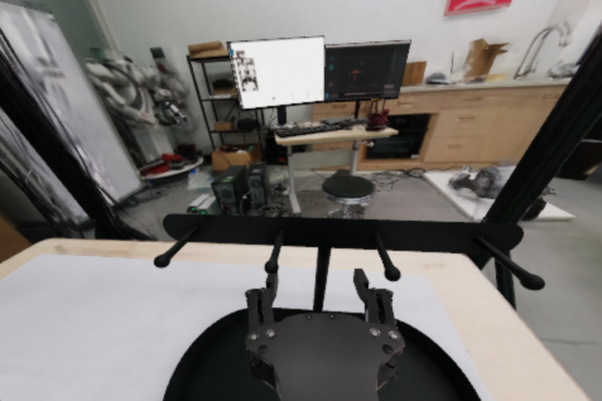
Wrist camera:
From the fingertips, the distance to point 244,337 comes to 15.4 centimetres.
In its own frame, the gripper should go toward point 224,343 by 11.3 centimetres to the left and 12.6 centimetres down.
The sideways and vertical offset from the gripper's axis to point 237,334 is 9.7 centimetres to the left and 12.3 centimetres down.
The approach depth from the fingertips to point 224,343 is about 1.9 centimetres.
